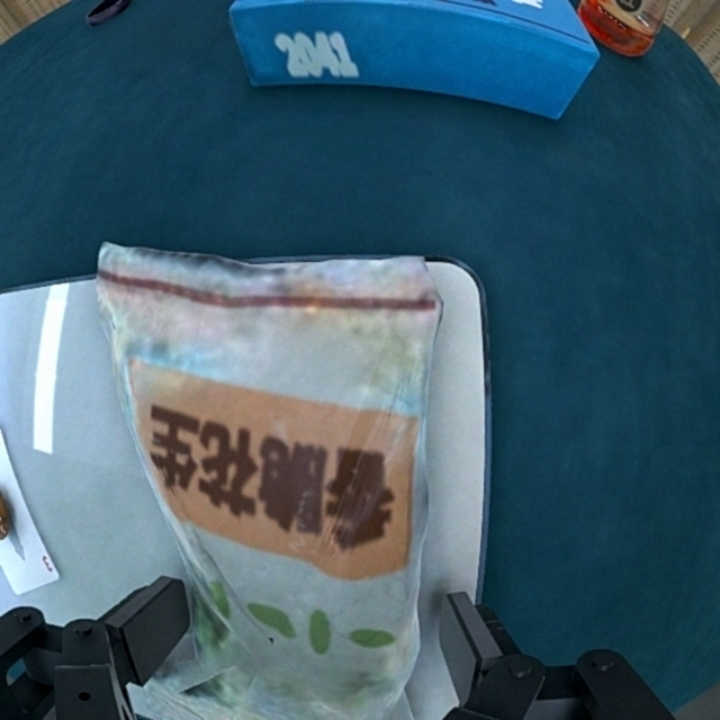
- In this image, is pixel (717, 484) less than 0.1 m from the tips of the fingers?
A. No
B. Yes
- A. No
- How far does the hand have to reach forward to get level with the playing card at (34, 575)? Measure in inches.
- 0.3 in
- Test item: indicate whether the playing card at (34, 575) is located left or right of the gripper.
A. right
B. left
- B. left
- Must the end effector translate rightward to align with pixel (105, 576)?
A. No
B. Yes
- A. No
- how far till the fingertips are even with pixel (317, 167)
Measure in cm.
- 1.5 cm
